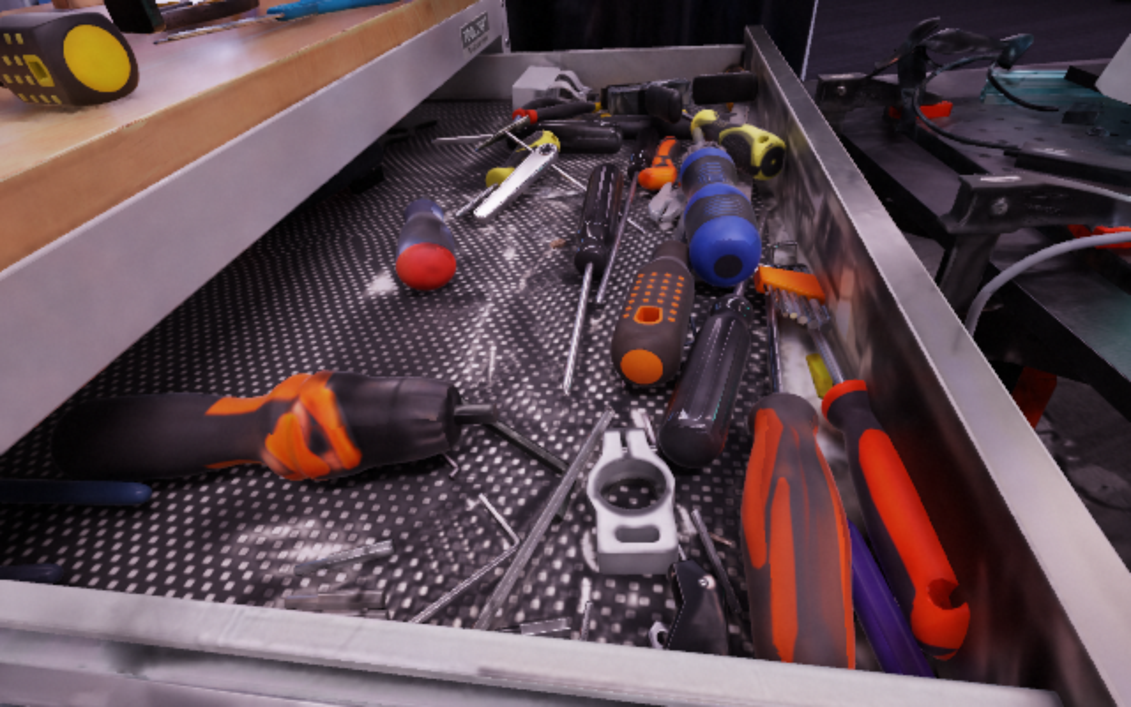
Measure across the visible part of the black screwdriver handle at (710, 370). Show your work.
Actual size ≈ 2.4 cm
Endpoints: (684, 363), (741, 379)
Size in pixels = √((741 − 684)² + (379 − 363)²) = 59 px
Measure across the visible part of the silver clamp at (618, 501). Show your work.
Actual size ≈ 2.8 cm
Endpoints: (588, 504), (674, 498)
Size in pixels = √((674 − 588)² + (504 − 498)²) = 86 px
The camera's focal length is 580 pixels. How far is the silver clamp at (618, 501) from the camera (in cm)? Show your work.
Distance from the camera = focal length × actual size ÷ size in pixels = 580 × 2.8 ÷ 86 = 18.9 cm
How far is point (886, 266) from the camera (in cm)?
21.6
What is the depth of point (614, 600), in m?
0.180
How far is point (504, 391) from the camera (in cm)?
25.9
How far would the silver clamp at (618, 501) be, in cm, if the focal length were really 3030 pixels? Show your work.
Distance from the camera = focal length × actual size ÷ size in pixels = 3030 × 2.8 ÷ 86 = 98.7 cm
